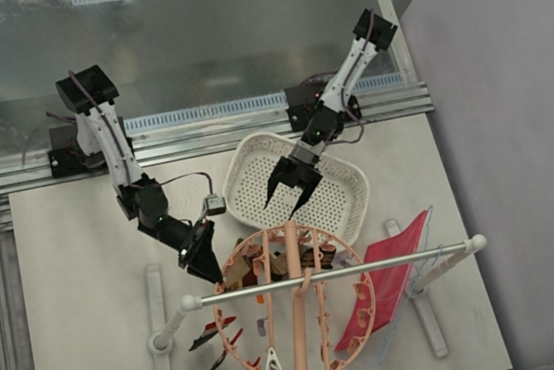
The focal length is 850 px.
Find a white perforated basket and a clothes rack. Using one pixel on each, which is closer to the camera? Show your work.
White perforated basket: at (243, 161), depth ~ 218.7 cm
Clothes rack: at (155, 344), depth ~ 194.1 cm
Depths: 194.1 < 218.7
Closer to the camera: clothes rack
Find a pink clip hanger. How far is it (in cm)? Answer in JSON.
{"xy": [294, 258], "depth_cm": 174.1}
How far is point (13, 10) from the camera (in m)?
2.19
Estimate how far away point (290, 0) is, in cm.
241.1
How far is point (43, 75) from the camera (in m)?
2.15
